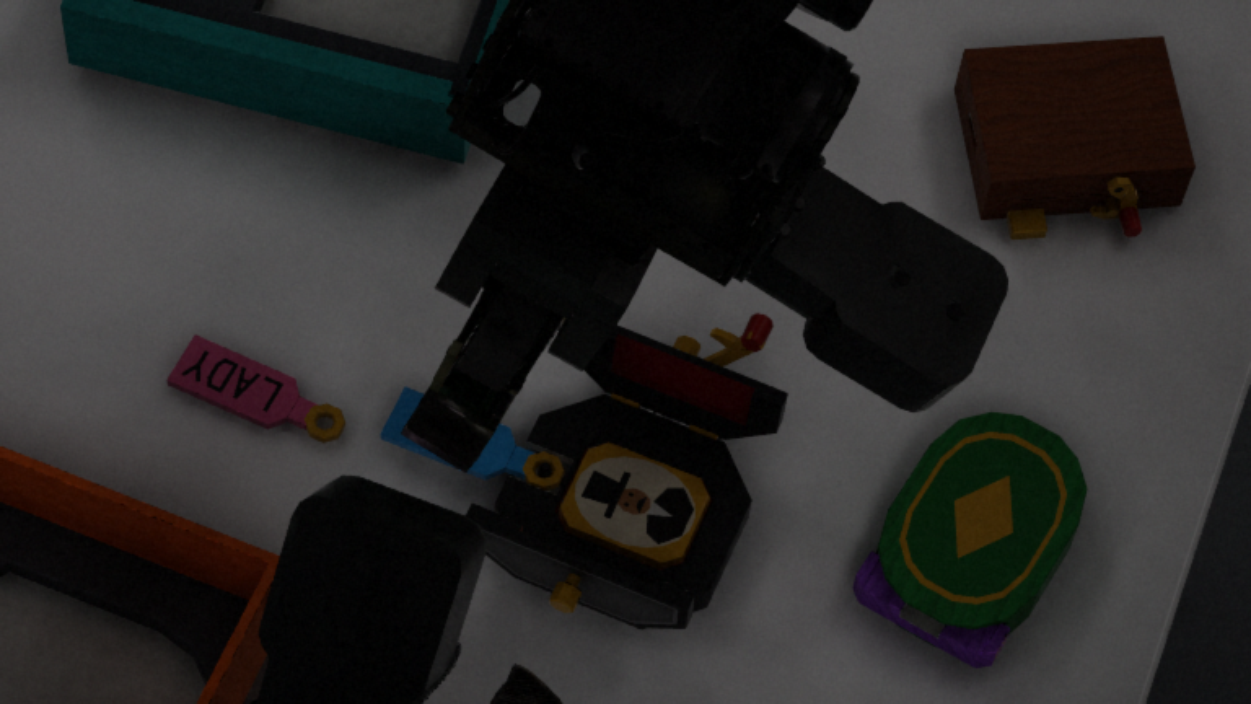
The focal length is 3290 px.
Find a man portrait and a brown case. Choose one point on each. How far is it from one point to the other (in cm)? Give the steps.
Man portrait: pixel (621, 517), depth ≈ 118.1 cm
Brown case: pixel (1059, 152), depth ≈ 125.9 cm
Offset in the image plane ≈ 21.5 cm
Depth offset = 125.9 − 118.1 = 7.8 cm
Distance = √(offset in the image plane² + depth offset²) = √(21.5² + 7.8²) = 22.9 cm
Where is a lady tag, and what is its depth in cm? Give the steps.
Pixel: (245, 396)
Edges: (179, 358), (343, 431)
Span in pixels = √((343 − 179)² + (431 − 358)²) = 180 px
Real span ≈ 6.8 cm
Distance from the camera = focal length × real span / span in pixels = 3290 × 6.8 / 180 = 124.3 cm
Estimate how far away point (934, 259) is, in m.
1.003
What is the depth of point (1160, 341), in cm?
125.3
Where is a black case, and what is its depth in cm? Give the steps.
Pixel: (536, 522)
Edges: (550, 605), (770, 318)
Span in pixels = √((770 − 550)² + (605 − 318)²) = 362 px
Real span ≈ 12.7 cm
Distance from the camera = focal length × real span / span in pixels = 3290 × 12.7 / 362 = 115.4 cm
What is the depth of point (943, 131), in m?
1.295
